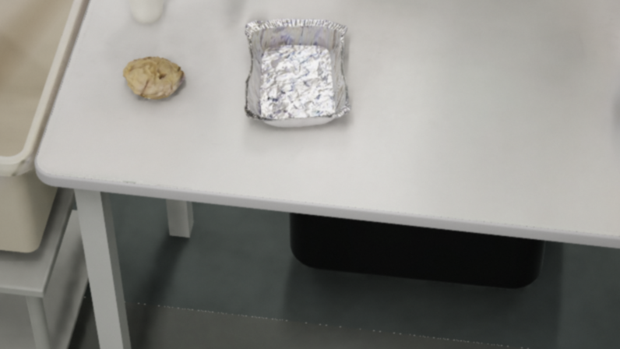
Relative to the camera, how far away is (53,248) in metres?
2.857

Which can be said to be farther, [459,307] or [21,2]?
[459,307]

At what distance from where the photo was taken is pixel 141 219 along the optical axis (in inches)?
136.24

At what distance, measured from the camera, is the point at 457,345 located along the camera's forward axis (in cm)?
325.0

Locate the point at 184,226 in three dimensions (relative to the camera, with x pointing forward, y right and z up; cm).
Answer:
(340.4, -24.5, -10.1)

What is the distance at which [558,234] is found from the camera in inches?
96.88

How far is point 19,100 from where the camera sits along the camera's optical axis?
3.023 meters

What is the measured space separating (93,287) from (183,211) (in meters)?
0.605

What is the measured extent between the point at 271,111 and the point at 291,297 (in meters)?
0.786

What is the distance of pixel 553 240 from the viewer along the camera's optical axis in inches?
97.29

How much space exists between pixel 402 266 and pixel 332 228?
15.8 cm

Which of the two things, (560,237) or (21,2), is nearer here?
(560,237)

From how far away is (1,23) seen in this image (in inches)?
115.28

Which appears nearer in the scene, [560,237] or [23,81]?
[560,237]

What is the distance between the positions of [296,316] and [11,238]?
72.1cm

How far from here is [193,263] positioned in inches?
133.24

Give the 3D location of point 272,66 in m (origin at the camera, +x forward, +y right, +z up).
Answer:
(2.676, -0.058, 0.165)
